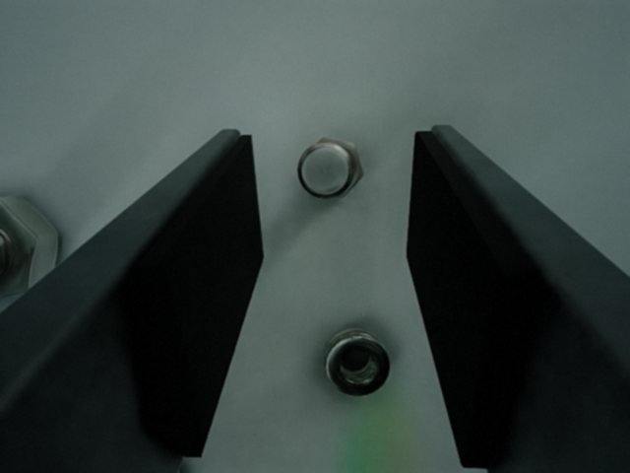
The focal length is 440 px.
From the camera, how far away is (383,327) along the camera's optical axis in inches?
5.51

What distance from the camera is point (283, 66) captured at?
129 mm

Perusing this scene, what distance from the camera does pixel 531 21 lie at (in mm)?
123

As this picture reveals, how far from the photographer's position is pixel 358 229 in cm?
13.5

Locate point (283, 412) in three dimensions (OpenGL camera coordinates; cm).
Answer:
(-1.1, -5.9, -14.7)

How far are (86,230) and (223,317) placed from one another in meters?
0.098

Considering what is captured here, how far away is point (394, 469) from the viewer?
0.486 ft

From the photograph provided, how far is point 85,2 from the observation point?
0.130 metres

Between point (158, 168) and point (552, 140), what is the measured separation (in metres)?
0.119

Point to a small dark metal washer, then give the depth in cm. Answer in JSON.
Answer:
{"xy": [368, 343], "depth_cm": 13.2}

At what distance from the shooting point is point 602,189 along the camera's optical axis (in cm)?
12.9

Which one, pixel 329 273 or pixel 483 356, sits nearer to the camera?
pixel 483 356

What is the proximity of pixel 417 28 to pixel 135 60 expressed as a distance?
0.084 m

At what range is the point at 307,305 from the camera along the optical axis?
0.141m

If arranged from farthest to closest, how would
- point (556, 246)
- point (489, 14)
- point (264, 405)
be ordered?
1. point (264, 405)
2. point (489, 14)
3. point (556, 246)

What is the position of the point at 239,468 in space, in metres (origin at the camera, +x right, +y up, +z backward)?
(-0.026, -0.081, -0.152)

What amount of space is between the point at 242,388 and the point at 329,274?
0.162 feet

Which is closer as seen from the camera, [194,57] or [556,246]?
[556,246]
